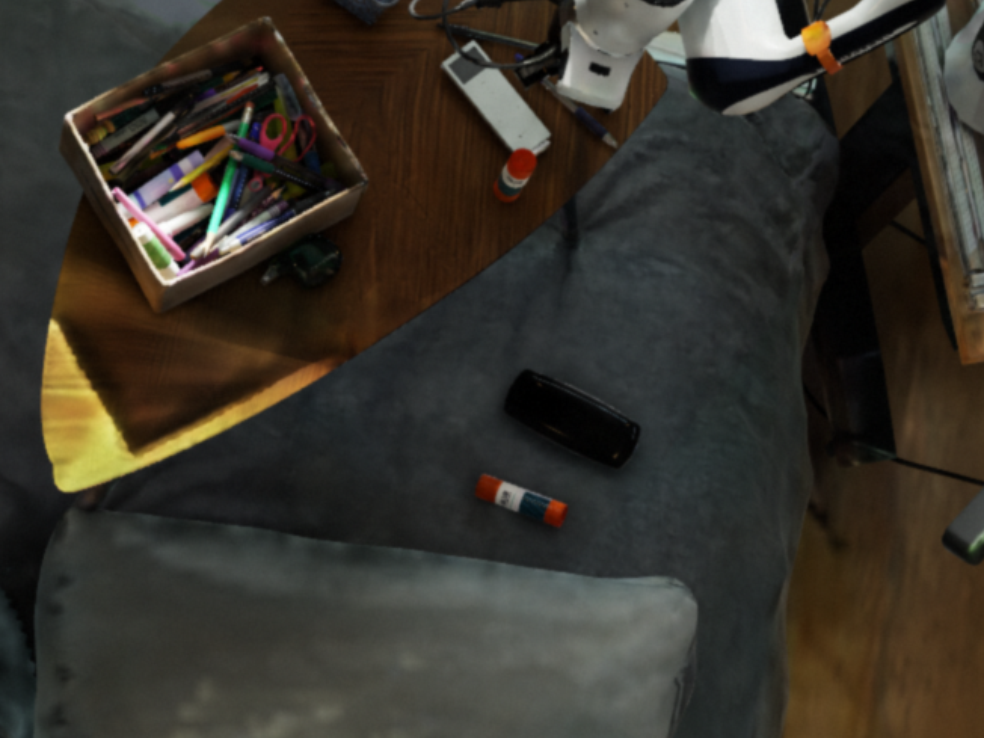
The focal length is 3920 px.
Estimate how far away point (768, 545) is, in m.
4.578
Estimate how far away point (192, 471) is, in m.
4.376
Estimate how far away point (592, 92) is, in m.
3.780
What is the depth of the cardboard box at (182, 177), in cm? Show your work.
Real size ≈ 25.0 cm
Edge pixels: (100, 220), (321, 105)
Size in pixels = sqrt((321 - 100)^2 + (220 - 105)^2) = 249 px
Depth = focal length * real size / size in pixels = 3920 * 25.0 / 249 = 393.6 cm
